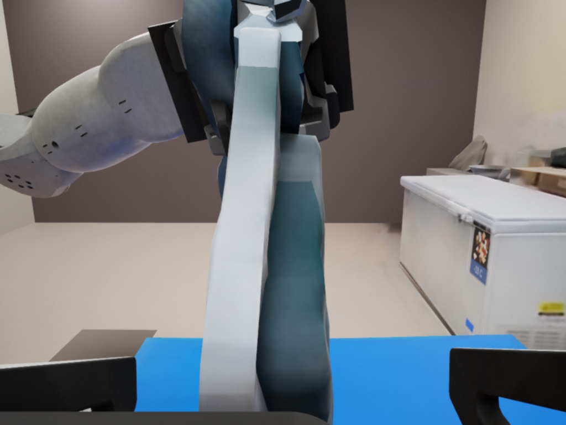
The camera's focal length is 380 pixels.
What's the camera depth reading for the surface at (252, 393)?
7.0 cm
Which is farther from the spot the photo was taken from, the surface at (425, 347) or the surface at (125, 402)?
The surface at (425, 347)
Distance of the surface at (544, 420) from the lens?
44.4 cm
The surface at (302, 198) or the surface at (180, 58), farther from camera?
The surface at (180, 58)
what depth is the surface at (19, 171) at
51.6 cm
